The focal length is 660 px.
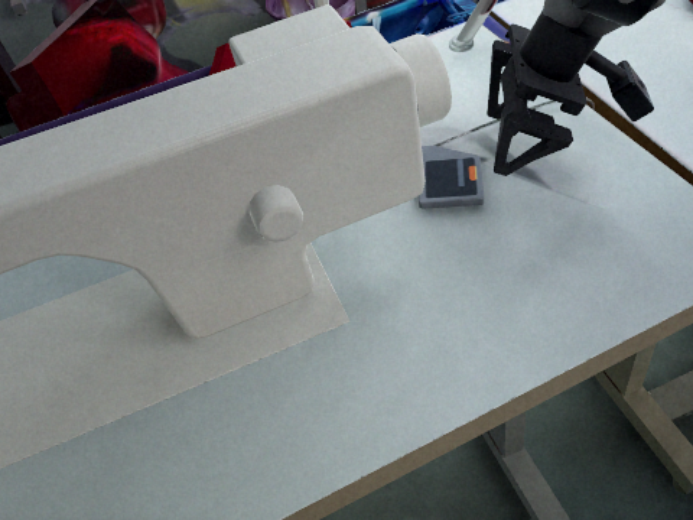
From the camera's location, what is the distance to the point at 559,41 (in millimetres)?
553

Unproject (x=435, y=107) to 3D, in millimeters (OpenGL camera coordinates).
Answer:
(74, 127, -546)

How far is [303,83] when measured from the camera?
508 millimetres

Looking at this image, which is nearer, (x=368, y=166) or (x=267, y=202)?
(x=267, y=202)

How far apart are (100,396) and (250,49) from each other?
339mm

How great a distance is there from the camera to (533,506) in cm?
116.3

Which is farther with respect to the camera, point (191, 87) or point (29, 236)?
point (191, 87)

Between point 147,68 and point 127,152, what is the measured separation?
1.107 metres

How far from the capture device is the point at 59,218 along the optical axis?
48.4 cm

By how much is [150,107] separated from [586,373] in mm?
426

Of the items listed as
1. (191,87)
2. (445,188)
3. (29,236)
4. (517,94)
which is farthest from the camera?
(445,188)

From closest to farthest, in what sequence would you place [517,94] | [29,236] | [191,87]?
[29,236] → [191,87] → [517,94]

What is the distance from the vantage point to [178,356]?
621 mm

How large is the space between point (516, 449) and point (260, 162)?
91.7 centimetres

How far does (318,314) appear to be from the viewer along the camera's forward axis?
626mm

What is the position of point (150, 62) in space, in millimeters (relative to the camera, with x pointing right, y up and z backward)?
(-441, 445, -1494)

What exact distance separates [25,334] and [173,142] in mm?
318

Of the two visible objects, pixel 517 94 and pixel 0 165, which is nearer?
pixel 0 165

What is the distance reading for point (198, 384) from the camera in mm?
596

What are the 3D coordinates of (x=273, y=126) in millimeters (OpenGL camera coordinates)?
(-55, 101, -496)

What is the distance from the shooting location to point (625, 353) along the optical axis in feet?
1.876

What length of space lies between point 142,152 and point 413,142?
220 mm

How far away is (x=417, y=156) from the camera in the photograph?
0.570m
